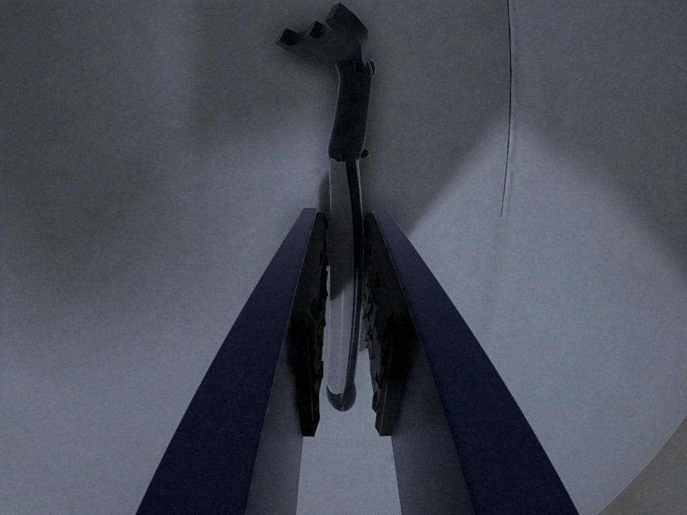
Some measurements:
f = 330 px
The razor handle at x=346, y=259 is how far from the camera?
8.2 centimetres.

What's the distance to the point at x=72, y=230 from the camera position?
7.4 centimetres.

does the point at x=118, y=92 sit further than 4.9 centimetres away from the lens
Yes.

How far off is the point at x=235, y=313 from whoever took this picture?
10.0 centimetres.

